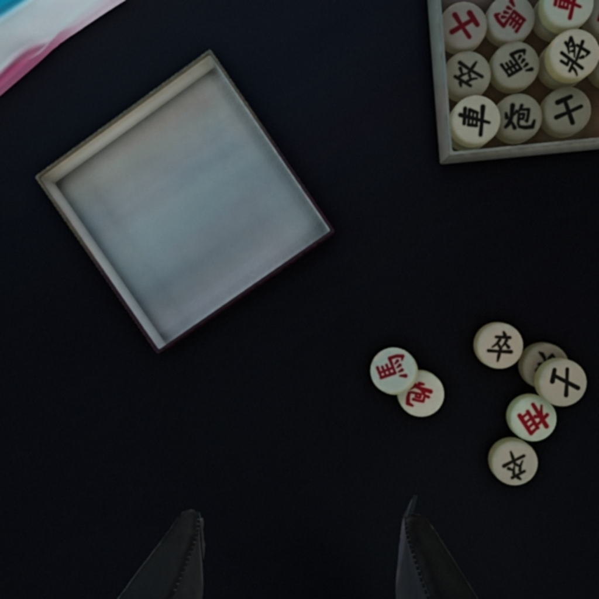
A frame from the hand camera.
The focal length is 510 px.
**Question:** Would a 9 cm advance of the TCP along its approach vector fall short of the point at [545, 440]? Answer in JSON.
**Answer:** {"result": true}

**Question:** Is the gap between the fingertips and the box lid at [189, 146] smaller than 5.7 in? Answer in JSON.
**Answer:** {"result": false}

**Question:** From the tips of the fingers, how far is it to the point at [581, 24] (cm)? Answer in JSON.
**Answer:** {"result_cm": 30.1}

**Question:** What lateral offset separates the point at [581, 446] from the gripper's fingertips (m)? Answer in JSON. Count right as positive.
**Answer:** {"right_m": 0.159}

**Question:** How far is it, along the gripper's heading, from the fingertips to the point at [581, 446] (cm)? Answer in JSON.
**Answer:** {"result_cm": 16.8}

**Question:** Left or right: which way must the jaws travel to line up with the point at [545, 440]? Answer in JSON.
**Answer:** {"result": "right"}

